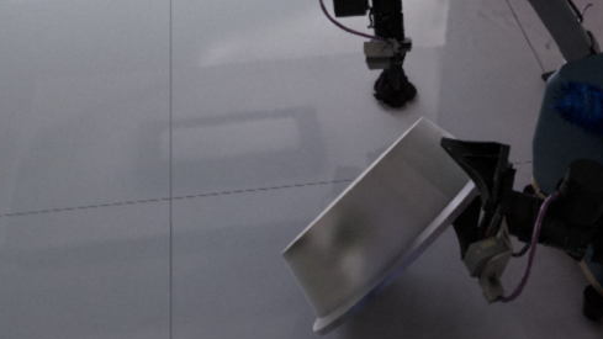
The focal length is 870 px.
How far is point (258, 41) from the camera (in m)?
1.97
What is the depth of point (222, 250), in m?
1.51
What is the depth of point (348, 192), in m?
1.17
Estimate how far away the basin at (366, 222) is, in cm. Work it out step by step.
Physical size ~ 13.0 cm
Edge pixels: (343, 192), (411, 262)
Size in the image = sqrt((411 - 343)**2 + (262 - 192)**2) = 98 px
Depth = focal length * physical size / size in the image = 870 * 13.0 / 98 = 115.4 cm
